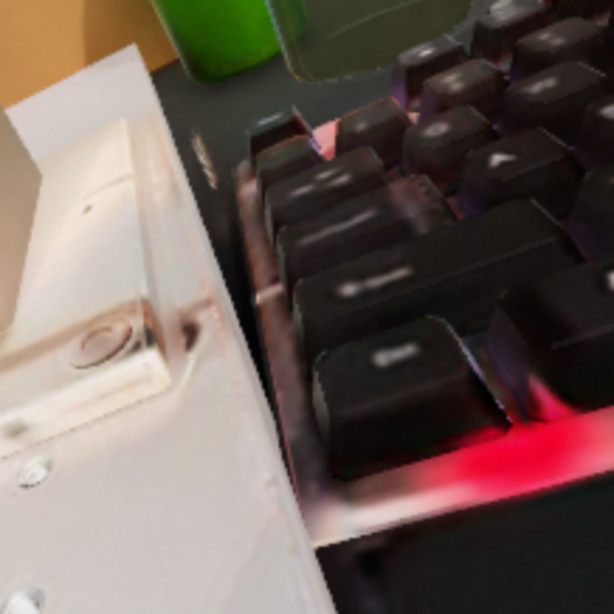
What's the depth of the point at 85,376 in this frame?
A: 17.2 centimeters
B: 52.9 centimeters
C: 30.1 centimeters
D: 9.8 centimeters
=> D: 9.8 centimeters
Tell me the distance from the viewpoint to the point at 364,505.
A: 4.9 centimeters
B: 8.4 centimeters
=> B: 8.4 centimeters
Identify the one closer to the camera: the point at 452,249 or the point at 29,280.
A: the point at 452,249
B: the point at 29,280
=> A: the point at 452,249
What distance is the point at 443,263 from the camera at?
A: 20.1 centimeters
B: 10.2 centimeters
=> B: 10.2 centimeters
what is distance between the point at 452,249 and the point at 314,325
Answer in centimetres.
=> 2.2 centimeters.
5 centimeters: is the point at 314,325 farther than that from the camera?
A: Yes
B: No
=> A: Yes
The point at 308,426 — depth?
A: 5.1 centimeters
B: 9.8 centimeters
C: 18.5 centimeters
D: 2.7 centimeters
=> B: 9.8 centimeters
